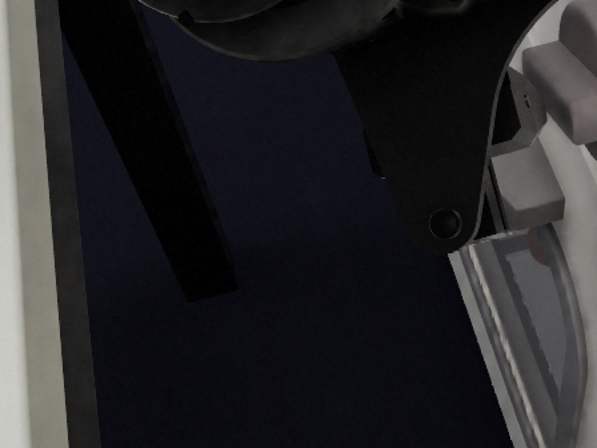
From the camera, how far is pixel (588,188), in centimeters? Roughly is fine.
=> about 30 centimetres
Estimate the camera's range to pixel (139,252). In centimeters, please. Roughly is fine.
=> about 83 centimetres
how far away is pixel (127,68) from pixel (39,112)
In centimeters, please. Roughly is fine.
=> about 39 centimetres
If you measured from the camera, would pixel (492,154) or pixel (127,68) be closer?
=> pixel (492,154)
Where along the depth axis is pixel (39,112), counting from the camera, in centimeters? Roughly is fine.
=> about 21 centimetres
